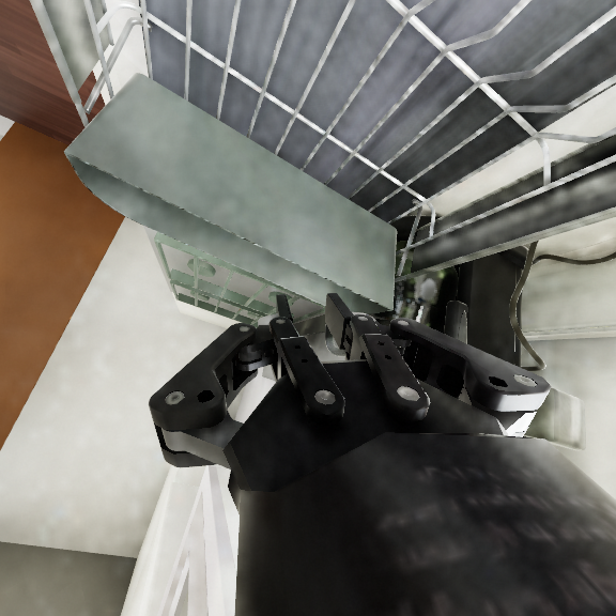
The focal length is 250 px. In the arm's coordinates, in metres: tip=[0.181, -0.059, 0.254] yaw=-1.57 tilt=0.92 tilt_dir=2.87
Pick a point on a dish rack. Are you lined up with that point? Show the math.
Dish rack: at (552, 190)
Spot straight below the gripper: (357, 117)
Error right in the image ≈ 0.141 m
Error up in the image ≈ 0.029 m, after correcting for the viewing angle (in raw pixels, the point is below the landing spot)
Image right, in the arm's axes = (cos(yaw), sin(yaw)) = (cos(-1.57), sin(-1.57)) = (0.001, -1.000)
Image up, in the arm's axes = (-sin(yaw), cos(yaw)) = (1.000, 0.001)
Move = error right × image right + error up × image up = 0.141 × (0.001, -1.000) + 0.029 × (1.000, 0.001) = (0.029, -0.141) m
Goal = tip + move = (0.181, -0.059) + (0.029, -0.141) = (0.210, -0.200) m
Length of the move = √(0.029² + (-0.141)²) = 0.144 m
Lined up (within 0.02 m)? 0.144 ≥ 0.02, so no
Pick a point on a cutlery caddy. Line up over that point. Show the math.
Cutlery caddy: at (141, 134)
Spot straight below the gripper: (357, 117)
Error right in the image ≈ -0.161 m
Error up in the image ≈ 0.006 m, after correcting for the viewing angle (in raw pixels, the point is below the landing spot)
Image right, in the arm's axes = (cos(yaw), sin(yaw)) = (cos(-1.57), sin(-1.57)) = (0.001, -1.000)
Image up, in the arm's axes = (-sin(yaw), cos(yaw)) = (1.000, 0.001)
Move = error right × image right + error up × image up = -0.161 × (0.001, -1.000) + 0.006 × (1.000, 0.001) = (0.006, 0.161) m
Goal = tip + move = (0.181, -0.059) + (0.006, 0.161) = (0.187, 0.102) m
Length of the move = √(0.006² + 0.161²) = 0.161 m
Already lined up (within 0.02 m)? 0.161 ≥ 0.02, so no
